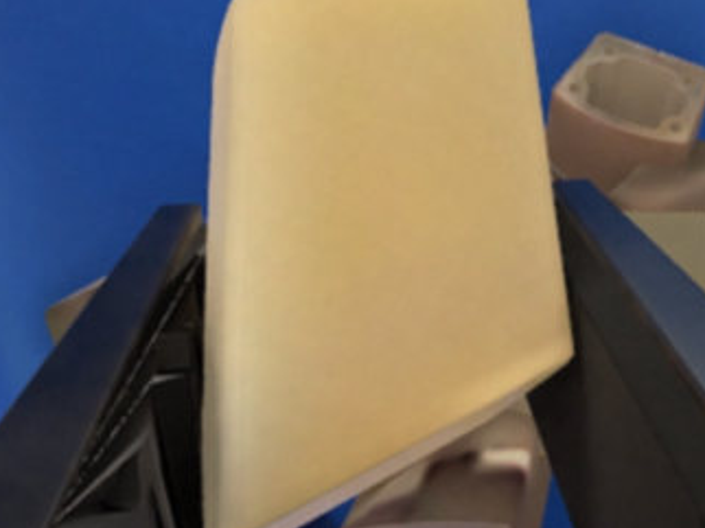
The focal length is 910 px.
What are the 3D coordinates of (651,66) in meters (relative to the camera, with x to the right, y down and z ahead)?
(0.078, -0.051, 0.234)

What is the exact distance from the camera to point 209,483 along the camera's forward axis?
58 millimetres

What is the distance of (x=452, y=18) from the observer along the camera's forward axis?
2.64 inches

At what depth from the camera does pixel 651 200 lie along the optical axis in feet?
0.715

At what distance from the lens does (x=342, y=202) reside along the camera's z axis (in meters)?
0.061

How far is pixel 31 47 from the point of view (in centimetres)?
20.3

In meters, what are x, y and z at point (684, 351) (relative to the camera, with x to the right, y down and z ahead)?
(0.019, 0.005, 0.052)

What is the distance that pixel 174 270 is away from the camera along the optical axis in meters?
0.071

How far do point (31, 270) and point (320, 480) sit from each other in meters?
0.158

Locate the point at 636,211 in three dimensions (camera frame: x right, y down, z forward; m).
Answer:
(0.068, -0.013, 0.217)

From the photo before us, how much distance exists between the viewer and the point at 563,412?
0.069 meters

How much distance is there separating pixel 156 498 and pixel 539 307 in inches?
1.10

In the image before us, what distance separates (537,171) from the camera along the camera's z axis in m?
0.065

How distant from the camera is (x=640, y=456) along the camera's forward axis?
1.93 inches
